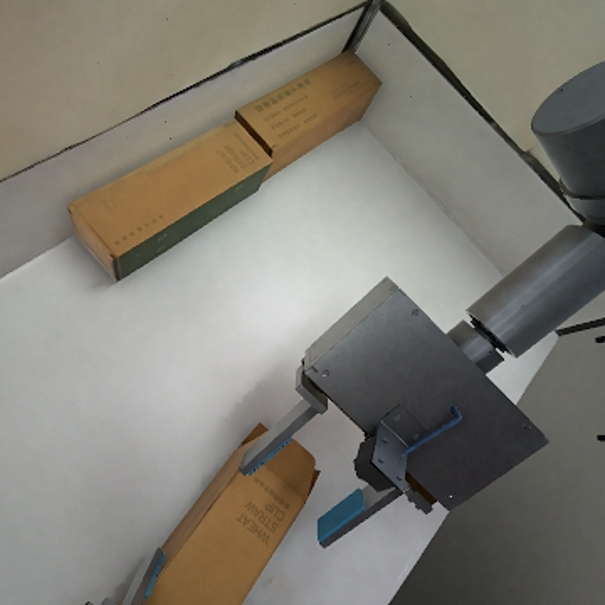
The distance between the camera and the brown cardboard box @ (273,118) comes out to 0.47 m.
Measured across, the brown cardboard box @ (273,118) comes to 0.09 m.
